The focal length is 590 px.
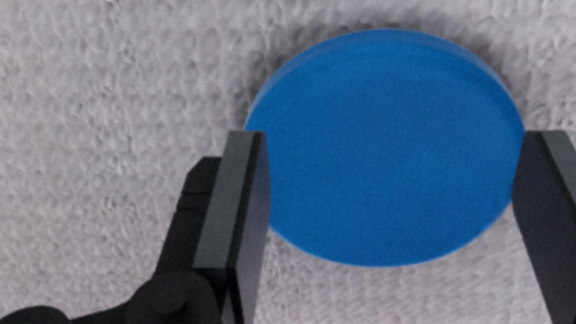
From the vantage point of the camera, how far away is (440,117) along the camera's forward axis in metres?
0.194

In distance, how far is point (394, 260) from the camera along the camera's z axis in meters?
0.238

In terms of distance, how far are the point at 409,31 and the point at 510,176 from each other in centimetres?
6.5

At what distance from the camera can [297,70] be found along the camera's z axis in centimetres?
19.0

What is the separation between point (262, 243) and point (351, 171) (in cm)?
9.6

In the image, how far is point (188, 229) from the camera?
10.4cm

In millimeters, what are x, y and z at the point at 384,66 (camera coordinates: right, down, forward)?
(30, -30, 184)

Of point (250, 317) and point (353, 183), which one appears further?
point (353, 183)

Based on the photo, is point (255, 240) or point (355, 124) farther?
point (355, 124)

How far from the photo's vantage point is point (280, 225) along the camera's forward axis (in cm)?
23.0

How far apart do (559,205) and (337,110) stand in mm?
103

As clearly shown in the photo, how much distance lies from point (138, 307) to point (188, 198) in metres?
0.028

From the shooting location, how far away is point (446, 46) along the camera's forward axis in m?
0.186

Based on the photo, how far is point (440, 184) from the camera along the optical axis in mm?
212

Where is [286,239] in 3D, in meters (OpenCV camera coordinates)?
(0.000, 0.030, 0.234)

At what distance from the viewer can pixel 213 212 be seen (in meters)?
0.101

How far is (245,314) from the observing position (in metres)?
0.102

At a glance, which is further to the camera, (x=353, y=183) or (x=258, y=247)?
(x=353, y=183)

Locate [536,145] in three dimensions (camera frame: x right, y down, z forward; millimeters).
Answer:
(48, -3, 111)

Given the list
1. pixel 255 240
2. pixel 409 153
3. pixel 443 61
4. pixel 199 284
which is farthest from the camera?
pixel 409 153

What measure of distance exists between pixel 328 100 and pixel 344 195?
0.137 feet

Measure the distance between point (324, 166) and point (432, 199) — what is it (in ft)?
0.140

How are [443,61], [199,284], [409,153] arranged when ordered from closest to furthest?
[199,284] < [443,61] < [409,153]
